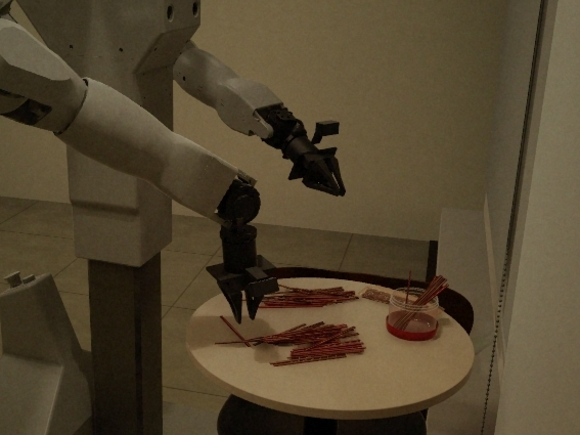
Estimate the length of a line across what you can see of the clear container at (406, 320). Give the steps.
Real size ≈ 8.4 cm
Edges: (387, 314), (437, 314)
Size in pixels = 437 - 387 = 50 px
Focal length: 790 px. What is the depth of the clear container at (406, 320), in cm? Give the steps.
Depth = focal length * real size / size in pixels = 790 * 8.4 / 50 = 132.7 cm
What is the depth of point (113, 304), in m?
1.667
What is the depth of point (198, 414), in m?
2.030
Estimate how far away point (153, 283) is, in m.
1.706
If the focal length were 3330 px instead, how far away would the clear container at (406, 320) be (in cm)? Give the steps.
Depth = focal length * real size / size in pixels = 3330 * 8.4 / 50 = 559.4 cm
